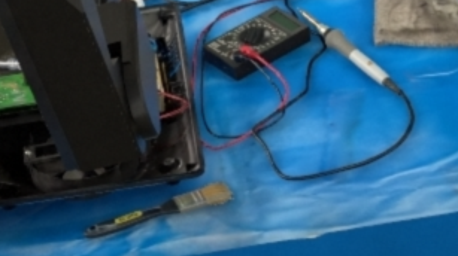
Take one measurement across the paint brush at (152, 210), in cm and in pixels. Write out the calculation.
Actual size ≈ 17.4 cm
Opposite edges: (85, 229), (227, 190)
Size in the image = √((227 − 85)² + (229 − 190)²) = 147 px
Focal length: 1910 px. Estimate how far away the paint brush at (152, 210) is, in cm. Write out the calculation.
Distance = focal length × actual size ÷ size in the image = 1910 × 17.4 ÷ 147 = 226.1 cm
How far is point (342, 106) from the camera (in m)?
2.332
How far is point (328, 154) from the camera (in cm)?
226.4
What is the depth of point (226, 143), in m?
2.309
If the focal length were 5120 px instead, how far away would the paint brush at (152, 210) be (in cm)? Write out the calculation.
Distance = focal length × actual size ÷ size in the image = 5120 × 17.4 ÷ 147 = 606.0 cm
